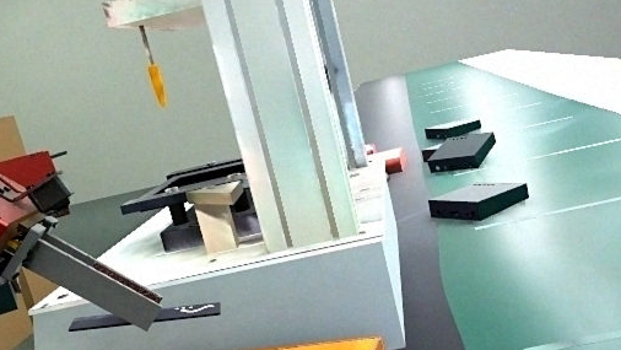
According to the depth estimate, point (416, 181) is 1.47 metres from the camera.
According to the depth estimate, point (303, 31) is 0.61 metres from the camera.
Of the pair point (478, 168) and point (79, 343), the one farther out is point (478, 168).
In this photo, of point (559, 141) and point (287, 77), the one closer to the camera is point (287, 77).
